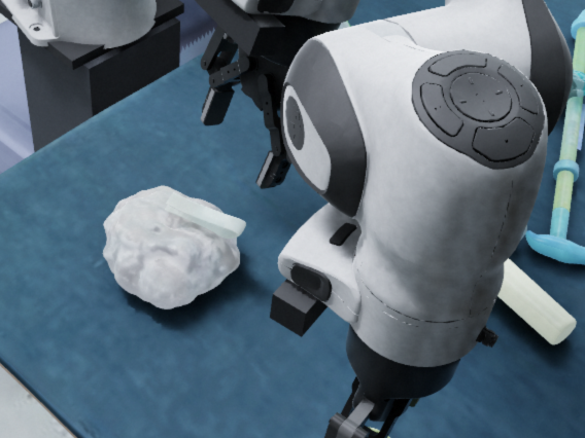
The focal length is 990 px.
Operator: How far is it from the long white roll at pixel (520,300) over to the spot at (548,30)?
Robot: 38.7cm
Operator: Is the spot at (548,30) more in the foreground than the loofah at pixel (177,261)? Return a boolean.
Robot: true
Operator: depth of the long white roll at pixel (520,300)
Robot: 92.8cm
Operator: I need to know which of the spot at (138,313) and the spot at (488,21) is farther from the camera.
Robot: the spot at (138,313)
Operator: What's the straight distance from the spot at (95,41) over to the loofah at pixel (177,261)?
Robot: 38.3cm
